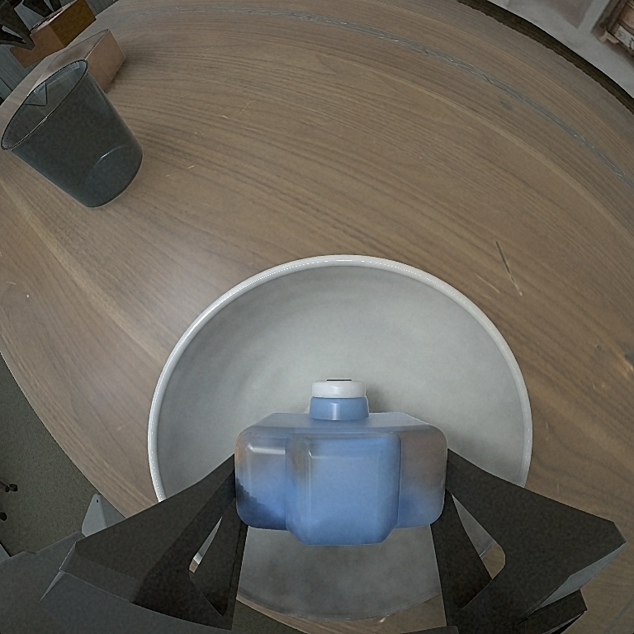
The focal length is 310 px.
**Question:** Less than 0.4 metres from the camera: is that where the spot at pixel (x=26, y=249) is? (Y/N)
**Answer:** Y

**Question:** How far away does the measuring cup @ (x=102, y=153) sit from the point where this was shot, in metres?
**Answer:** 0.147 metres

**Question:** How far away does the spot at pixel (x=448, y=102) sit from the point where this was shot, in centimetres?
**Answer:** 19.6 centimetres

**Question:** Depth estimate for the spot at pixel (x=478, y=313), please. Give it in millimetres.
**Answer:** 99 millimetres

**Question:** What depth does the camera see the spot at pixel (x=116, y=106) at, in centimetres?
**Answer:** 21.6 centimetres

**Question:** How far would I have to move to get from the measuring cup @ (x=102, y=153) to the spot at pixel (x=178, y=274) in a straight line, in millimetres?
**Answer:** 101 millimetres

